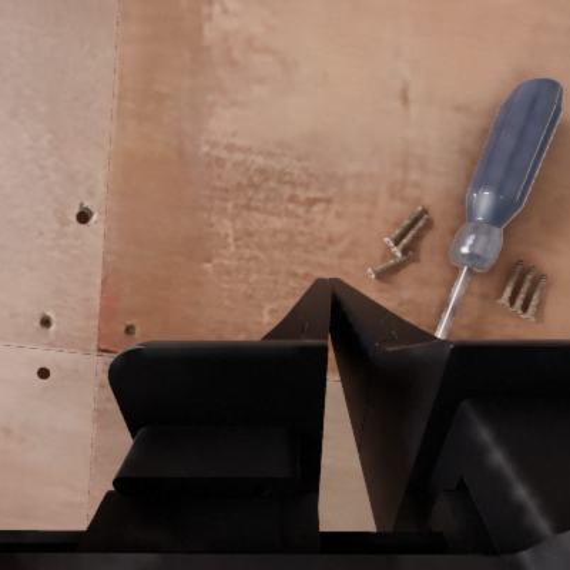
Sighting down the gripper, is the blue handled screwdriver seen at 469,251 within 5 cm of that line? no
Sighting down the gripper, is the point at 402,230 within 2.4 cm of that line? no
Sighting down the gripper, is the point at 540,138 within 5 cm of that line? no
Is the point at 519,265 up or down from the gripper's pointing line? The gripper should go down.
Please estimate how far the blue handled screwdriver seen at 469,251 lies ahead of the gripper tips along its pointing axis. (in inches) About 1.7 in along the axis.
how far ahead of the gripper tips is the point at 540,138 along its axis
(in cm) Around 5.9 cm forward.
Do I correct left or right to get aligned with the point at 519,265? Right, that's it.
